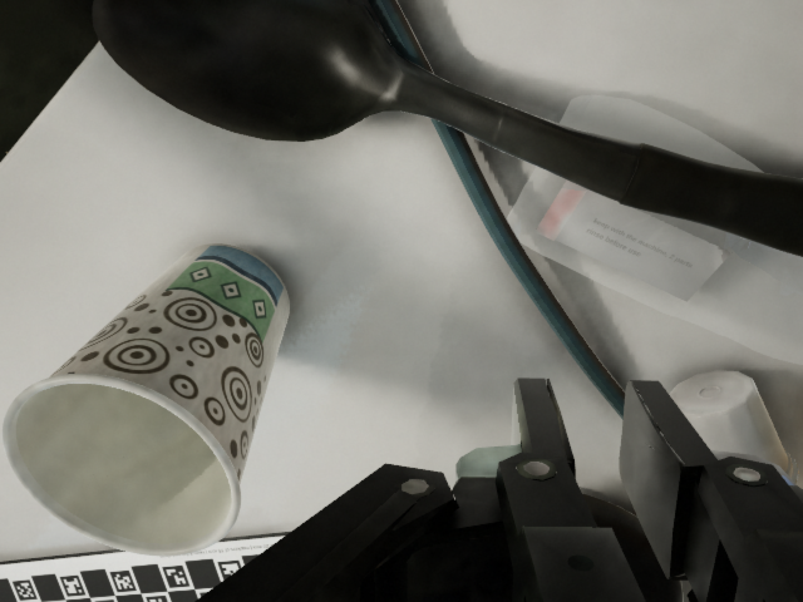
To point the jaws dead-on at the black spoon at pixel column 330, row 73, how much should they move horizontally and vertically in the gripper frame?
a. right: 7.0 centimetres, up: 6.9 centimetres
b. left: 7.0 centimetres, up: 6.9 centimetres
c. left: 7.0 centimetres, down: 6.9 centimetres
d. right: 7.0 centimetres, down: 6.9 centimetres
-> b
I need the offset from my fingertips to the point at column 164, row 591 along my own left/right, up/down and forward/back axes.
a. left: 19.5 centimetres, up: 24.2 centimetres, forward: 27.4 centimetres
b. left: 19.5 centimetres, down: 24.2 centimetres, forward: 27.4 centimetres
c. right: 19.5 centimetres, down: 24.2 centimetres, forward: 27.4 centimetres
d. right: 19.5 centimetres, up: 24.2 centimetres, forward: 27.4 centimetres
-> b
how much to nudge the hand left or right for the paper cup at pixel column 136, row 425
a. right: 15.8 centimetres
b. left: 15.8 centimetres
-> b
Robot, how far forward along the gripper's pointing direction is the paper cup at pixel column 136, row 425 from your fingertips?
a. 7.1 centimetres
b. 16.1 centimetres
c. 10.7 centimetres
-> b
Relative to my gripper, is the point at column 594, row 148 on the left or the right?
a. left
b. right
-> b
